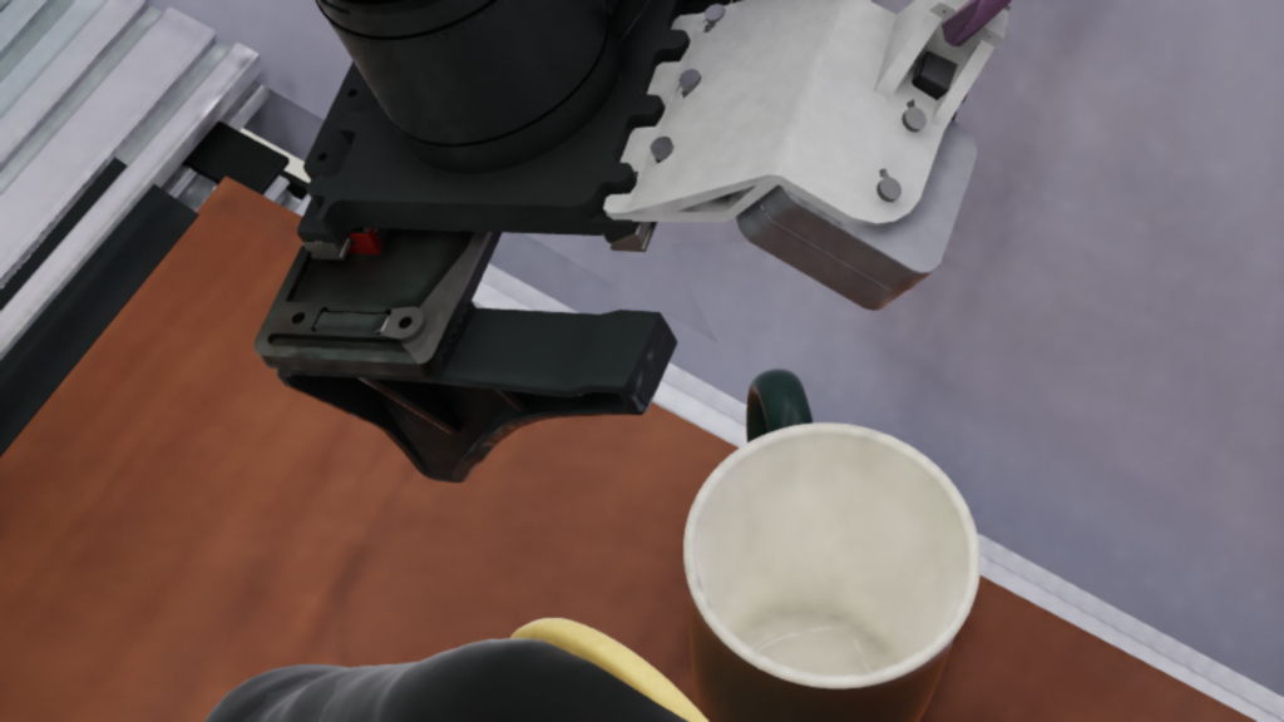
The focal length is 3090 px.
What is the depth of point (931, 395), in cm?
103.8
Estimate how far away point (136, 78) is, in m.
1.11
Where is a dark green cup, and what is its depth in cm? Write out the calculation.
Pixel: (783, 627)
Edges: (683, 545), (979, 545)
Apparent size = 979 - 683 = 296 px
Actual size: about 8.6 cm
Depth = focal length * actual size / apparent size = 3090 * 8.6 / 296 = 89.8 cm
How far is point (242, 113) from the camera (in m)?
1.13
